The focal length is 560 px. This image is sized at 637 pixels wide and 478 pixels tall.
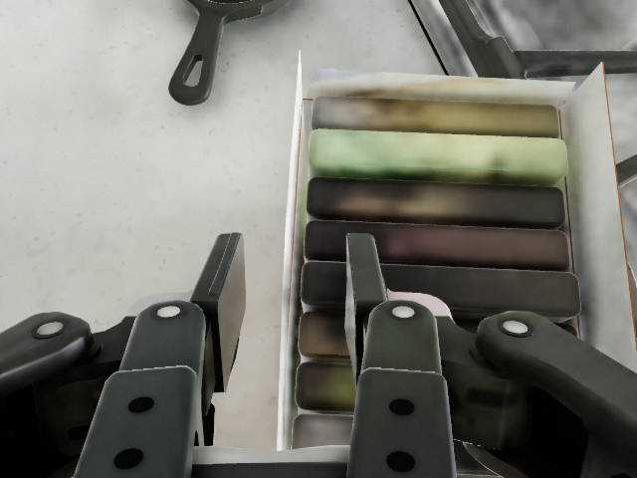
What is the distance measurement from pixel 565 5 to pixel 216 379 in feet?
1.162

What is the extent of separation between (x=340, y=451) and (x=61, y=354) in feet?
0.155

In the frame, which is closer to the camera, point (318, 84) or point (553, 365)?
point (553, 365)

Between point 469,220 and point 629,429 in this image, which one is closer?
point 629,429

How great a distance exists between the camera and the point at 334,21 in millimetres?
324

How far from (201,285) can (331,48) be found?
9.42 inches

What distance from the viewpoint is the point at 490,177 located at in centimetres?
17.4

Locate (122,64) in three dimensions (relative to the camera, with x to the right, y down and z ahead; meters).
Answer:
(-0.111, -0.099, 0.316)

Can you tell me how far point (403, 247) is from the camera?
0.168 metres

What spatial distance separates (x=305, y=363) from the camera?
159 millimetres

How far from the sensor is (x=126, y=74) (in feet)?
1.030

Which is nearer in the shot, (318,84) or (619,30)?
(318,84)

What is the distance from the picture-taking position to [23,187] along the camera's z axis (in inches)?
11.57

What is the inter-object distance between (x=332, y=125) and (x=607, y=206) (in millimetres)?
84

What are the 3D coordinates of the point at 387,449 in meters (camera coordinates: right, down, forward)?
(0.008, 0.024, 0.063)

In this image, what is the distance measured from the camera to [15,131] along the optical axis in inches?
11.96

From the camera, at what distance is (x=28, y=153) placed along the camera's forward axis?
0.983ft
